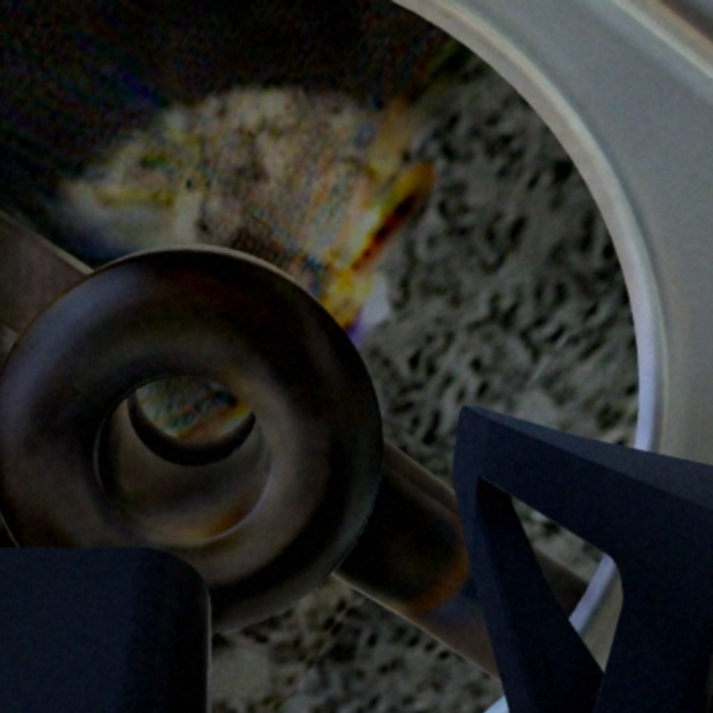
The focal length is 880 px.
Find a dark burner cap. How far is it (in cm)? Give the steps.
Location: (325, 482)
Endpoints: (11, 346), (372, 505)
Size in the image = √((372 − 11)² + (505 − 346)²) = 394 px
Real size ≈ 6.7 cm
Depth = focal length × real size ÷ size in the image = 880 × 6.7 ÷ 394 = 15.0 cm
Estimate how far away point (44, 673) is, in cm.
6.1
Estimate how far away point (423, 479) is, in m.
0.196
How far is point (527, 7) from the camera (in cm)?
14.2
